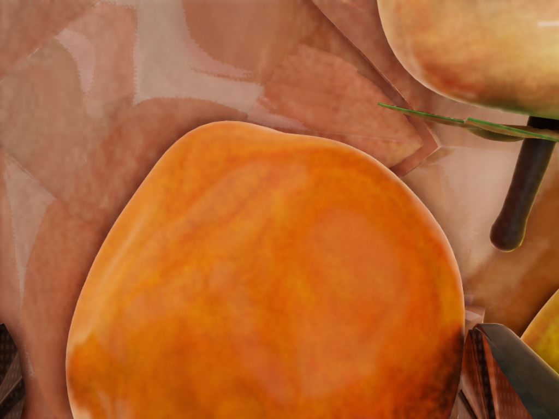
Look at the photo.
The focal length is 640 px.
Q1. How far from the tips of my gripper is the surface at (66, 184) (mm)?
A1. Estimated at 44 mm.

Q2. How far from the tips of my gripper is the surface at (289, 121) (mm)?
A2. Estimated at 47 mm.

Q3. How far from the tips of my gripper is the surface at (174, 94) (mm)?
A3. Estimated at 49 mm.

